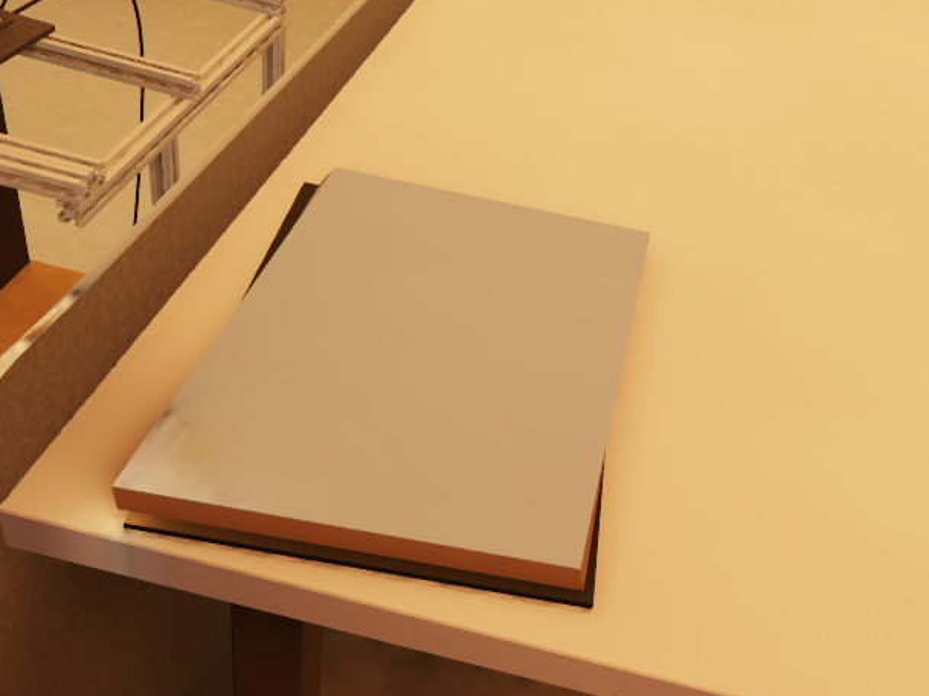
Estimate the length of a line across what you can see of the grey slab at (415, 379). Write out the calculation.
Actual span ≈ 21.1 cm
Endpoints: (210, 344), (613, 414)
Span in the image = sqrt((613 - 210)^2 + (414 - 344)^2) = 409 px
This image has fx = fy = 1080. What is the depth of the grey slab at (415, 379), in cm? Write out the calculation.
Distance from the camera = focal length * actual span / span in the image = 1080 * 21.1 / 409 = 55.7 cm
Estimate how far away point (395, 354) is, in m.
0.58
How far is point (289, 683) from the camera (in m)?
0.61
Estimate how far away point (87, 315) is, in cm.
55.5
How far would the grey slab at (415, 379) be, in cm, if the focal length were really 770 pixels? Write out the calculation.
Distance from the camera = focal length * actual span / span in the image = 770 * 21.1 / 409 = 39.7 cm
